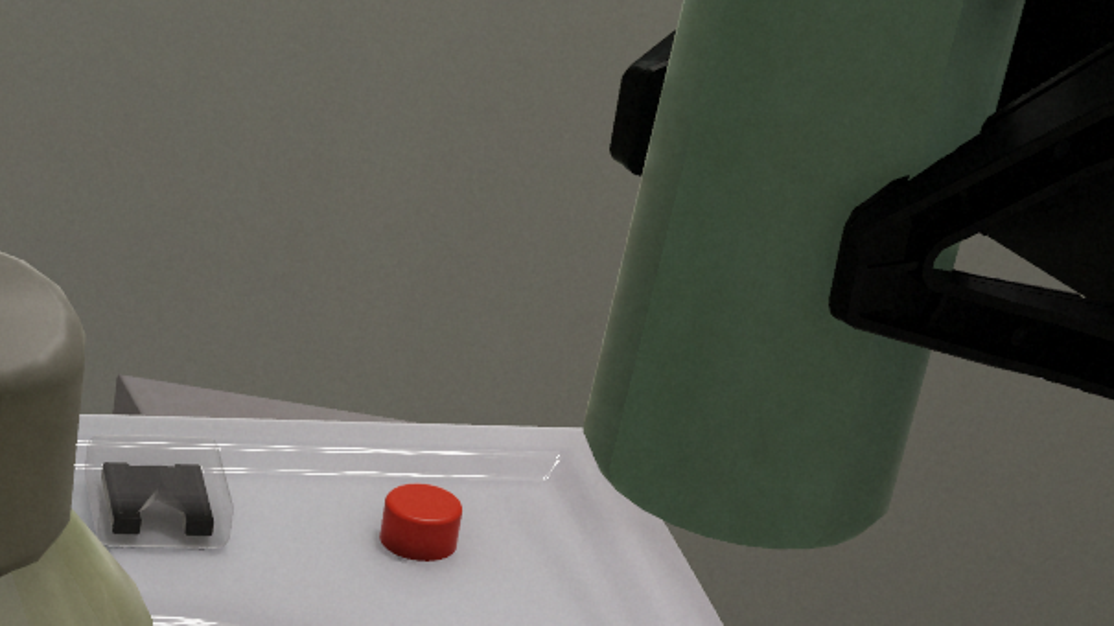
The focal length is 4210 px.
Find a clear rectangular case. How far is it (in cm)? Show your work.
Pixel: (155, 510)
Edge pixels: (86, 489), (230, 492)
Size in the image = √((230 − 86)² + (492 − 489)²) = 144 px
Actual size ≈ 5.2 cm
Depth = focal length × actual size ÷ size in the image = 4210 × 5.2 ÷ 144 = 152.0 cm
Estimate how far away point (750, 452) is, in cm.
51.9
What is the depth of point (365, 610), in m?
1.481
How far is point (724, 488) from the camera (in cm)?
52.1
